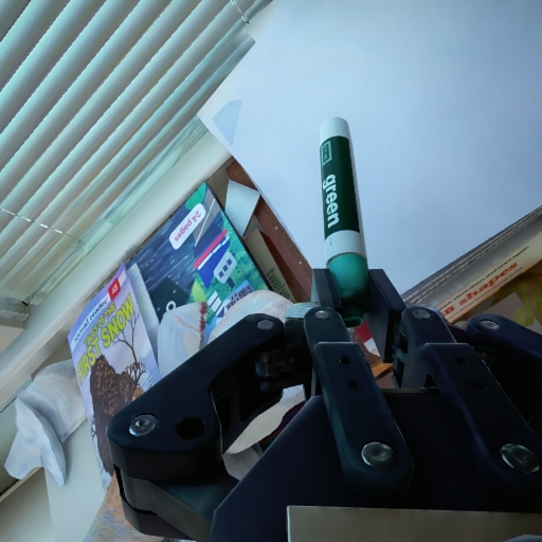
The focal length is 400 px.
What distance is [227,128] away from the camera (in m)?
0.370

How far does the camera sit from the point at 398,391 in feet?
0.312

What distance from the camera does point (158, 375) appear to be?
37.9 cm

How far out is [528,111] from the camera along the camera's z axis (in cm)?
23.1

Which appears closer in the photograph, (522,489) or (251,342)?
(522,489)

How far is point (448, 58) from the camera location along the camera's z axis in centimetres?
26.7

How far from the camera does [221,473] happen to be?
8.1 cm

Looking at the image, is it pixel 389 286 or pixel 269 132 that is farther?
pixel 269 132

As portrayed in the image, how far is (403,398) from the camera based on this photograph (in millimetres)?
93

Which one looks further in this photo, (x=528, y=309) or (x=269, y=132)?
(x=269, y=132)

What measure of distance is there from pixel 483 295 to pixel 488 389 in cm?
20.5

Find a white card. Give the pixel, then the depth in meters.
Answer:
(241, 206), 0.413 meters

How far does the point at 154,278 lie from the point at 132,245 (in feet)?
0.195

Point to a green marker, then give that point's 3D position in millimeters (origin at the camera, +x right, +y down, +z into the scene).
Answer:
(339,242), at (29, -12, 168)

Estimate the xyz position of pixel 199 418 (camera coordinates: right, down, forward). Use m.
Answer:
(-0.015, 0.031, 0.083)

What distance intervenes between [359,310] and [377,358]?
17.1 centimetres

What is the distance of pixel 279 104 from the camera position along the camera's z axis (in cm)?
34.1

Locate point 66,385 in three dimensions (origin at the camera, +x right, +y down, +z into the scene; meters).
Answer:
(-0.280, 0.157, 0.544)

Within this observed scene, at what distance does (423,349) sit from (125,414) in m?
0.074
